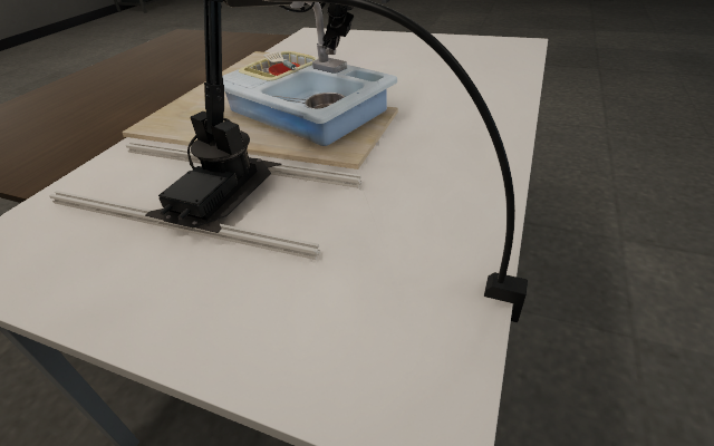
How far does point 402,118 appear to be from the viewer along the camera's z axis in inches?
41.09

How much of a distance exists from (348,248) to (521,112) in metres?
0.628

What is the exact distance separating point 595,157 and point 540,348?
1304mm

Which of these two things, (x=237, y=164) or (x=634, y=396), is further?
(x=634, y=396)

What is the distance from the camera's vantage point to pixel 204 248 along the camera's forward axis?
0.712m

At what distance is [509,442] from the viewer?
1.135 metres

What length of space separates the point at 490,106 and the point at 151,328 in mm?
909

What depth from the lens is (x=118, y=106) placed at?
1260mm

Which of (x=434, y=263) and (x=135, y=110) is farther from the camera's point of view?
(x=135, y=110)

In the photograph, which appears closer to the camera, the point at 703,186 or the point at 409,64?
the point at 409,64

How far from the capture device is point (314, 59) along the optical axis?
3.685ft

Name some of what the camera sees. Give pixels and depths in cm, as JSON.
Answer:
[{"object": "blue toy sink", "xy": [325, 78], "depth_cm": 105.5}, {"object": "yellow drying rack", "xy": [269, 76], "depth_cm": 105.5}]

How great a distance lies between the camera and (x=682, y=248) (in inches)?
65.11

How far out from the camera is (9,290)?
26.04 inches

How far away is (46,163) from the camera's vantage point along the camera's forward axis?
101.3 cm

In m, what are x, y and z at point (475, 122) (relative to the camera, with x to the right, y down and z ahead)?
(0.286, -0.243, 1.007)

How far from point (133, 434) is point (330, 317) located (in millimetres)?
944

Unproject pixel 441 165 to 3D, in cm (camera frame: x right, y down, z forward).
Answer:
(17.5, -11.9, 86.7)
